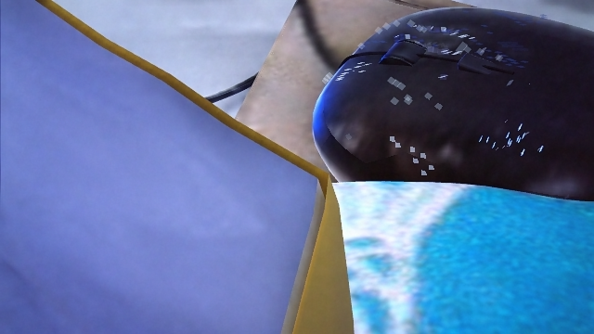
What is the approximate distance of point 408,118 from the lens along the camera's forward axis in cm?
57.7

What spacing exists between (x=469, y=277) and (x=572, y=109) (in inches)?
2.44

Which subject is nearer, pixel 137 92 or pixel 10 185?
pixel 137 92

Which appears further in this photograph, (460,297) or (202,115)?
(460,297)

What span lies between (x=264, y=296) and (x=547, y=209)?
30.1 centimetres

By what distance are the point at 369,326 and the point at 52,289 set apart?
0.763ft

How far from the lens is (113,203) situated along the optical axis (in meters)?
0.26

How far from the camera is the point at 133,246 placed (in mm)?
261

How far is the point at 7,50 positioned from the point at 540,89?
330mm

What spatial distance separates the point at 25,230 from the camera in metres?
0.27

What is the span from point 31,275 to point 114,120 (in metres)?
0.04

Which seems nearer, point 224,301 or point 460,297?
point 224,301

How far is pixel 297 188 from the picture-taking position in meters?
0.23

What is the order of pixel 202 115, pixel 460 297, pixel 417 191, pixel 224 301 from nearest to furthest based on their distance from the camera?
pixel 202 115 < pixel 224 301 < pixel 460 297 < pixel 417 191

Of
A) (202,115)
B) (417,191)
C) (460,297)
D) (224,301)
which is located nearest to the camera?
(202,115)

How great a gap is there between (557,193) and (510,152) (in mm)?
15

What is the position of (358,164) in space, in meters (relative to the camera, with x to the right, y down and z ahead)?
(0.015, -0.001, 0.584)

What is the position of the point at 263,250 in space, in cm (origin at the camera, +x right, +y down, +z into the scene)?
(-0.4, 0.9, 24.8)

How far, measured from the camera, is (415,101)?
579 mm

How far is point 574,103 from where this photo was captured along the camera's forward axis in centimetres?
56.4

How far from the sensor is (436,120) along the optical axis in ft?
1.88

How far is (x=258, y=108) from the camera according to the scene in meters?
0.62

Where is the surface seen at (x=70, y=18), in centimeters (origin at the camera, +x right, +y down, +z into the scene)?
(-2.3, -1.5, 24.0)
